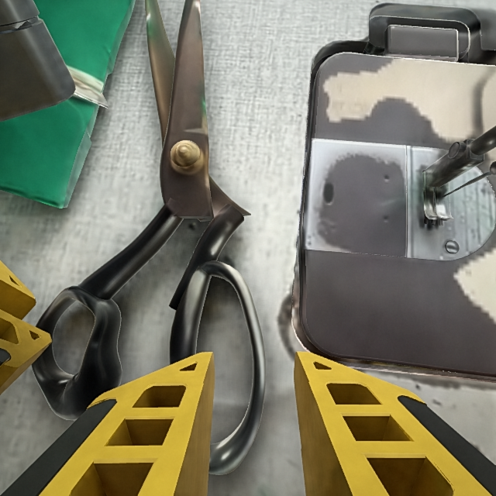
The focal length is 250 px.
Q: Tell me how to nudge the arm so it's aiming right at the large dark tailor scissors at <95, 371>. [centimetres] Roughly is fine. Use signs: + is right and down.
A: -7, 1
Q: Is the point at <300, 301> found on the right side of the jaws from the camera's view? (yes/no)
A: yes
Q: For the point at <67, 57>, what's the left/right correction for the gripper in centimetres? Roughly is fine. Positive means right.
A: -10
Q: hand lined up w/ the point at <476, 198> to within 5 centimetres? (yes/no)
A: no
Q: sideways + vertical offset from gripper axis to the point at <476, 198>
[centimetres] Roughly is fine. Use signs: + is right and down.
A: 12, -4
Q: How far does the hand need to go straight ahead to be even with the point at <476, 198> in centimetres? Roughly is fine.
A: 7
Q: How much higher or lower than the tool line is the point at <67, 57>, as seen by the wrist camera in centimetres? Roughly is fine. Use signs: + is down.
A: -11
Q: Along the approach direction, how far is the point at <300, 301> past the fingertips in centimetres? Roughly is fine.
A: 4
